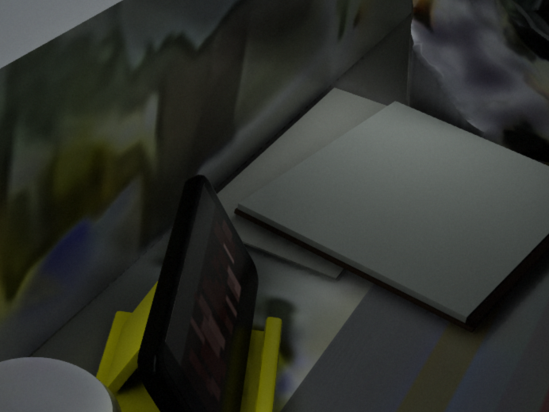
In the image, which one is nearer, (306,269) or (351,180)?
(306,269)

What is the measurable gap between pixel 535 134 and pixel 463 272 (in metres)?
0.17

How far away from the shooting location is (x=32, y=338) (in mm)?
526

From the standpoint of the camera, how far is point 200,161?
63.4cm

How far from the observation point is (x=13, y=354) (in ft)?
1.69

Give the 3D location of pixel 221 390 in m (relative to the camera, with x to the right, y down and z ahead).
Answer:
(-0.022, 0.076, 0.487)

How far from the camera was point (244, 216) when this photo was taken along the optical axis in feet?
2.10

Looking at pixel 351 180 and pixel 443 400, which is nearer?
pixel 443 400

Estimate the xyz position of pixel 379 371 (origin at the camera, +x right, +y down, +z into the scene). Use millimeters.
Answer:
(49, 78, 552)

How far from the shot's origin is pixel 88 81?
49.1 centimetres

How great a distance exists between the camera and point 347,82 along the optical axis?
31.88 inches

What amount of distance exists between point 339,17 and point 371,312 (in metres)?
0.25

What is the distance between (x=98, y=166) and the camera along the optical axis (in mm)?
526

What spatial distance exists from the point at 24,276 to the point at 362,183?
241 mm

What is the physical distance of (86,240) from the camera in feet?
1.77

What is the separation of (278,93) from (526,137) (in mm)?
163

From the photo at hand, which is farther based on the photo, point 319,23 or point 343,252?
point 319,23
